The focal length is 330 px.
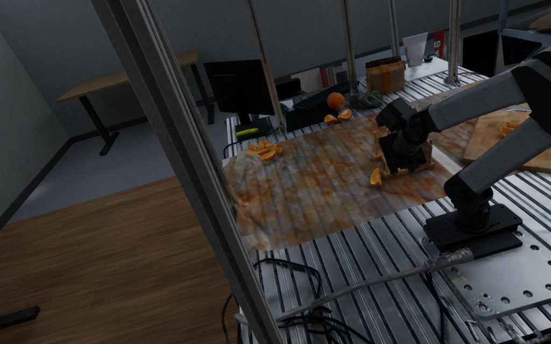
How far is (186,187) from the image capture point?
0.309m

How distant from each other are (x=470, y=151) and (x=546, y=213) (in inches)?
11.38

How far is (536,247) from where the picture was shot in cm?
70.6

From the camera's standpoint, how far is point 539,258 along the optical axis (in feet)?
2.233

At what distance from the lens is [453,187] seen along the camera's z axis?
69.0 centimetres

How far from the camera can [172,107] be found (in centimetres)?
26.7

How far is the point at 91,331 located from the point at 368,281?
5.615 ft

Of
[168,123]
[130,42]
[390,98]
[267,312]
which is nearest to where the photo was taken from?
[130,42]

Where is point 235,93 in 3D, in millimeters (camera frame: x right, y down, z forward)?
(-187, -369, 1537)

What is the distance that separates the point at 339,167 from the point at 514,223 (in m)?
0.539

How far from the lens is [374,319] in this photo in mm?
674

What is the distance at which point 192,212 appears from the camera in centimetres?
242.8

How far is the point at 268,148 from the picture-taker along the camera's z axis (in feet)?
4.368

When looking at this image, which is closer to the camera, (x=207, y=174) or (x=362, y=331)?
(x=207, y=174)

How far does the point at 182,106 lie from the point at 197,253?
1.916m

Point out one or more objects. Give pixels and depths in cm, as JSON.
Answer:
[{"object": "gray cloth", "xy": [367, 98], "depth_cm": 149.8}, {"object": "cardboard box", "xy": [394, 74], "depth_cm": 150.2}, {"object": "black keyboard", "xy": [317, 101], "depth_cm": 161.3}]

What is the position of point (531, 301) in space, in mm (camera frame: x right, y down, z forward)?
(483, 245, 614)

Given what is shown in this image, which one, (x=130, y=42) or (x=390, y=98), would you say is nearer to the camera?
(x=130, y=42)
